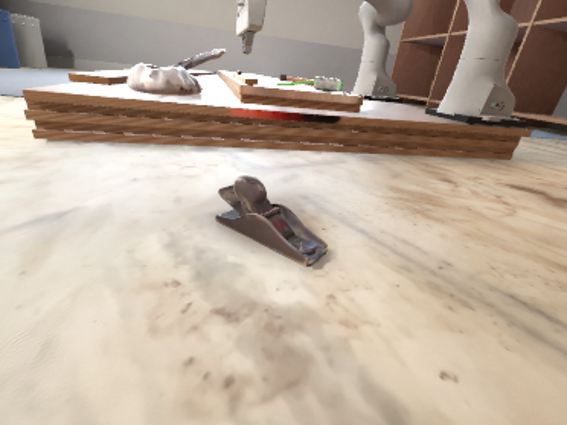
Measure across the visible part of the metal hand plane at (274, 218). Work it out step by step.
True size ≈ 13.6 cm
Edge pixels: (218, 190), (327, 246)
Size in pixels = √((327 − 218)² + (246 − 190)²) = 123 px
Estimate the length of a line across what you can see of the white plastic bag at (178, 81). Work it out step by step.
True size ≈ 7.3 cm
Edge pixels: (175, 64), (181, 95)
Size in pixels = √((181 − 175)² + (95 − 64)²) = 32 px
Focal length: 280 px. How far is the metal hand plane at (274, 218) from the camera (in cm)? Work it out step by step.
Depth = focal length × true size / size in pixels = 280 × 13.6 / 123 = 31.0 cm
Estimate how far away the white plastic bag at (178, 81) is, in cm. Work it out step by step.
Depth = focal length × true size / size in pixels = 280 × 7.3 / 32 = 63.9 cm
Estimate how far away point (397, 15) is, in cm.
111.1
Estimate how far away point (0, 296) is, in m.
0.21
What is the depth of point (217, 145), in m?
0.62
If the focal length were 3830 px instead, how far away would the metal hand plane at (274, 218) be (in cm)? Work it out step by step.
Depth = focal length × true size / size in pixels = 3830 × 13.6 / 123 = 423.5 cm
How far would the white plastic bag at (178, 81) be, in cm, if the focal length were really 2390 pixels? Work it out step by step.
Depth = focal length × true size / size in pixels = 2390 × 7.3 / 32 = 545.2 cm
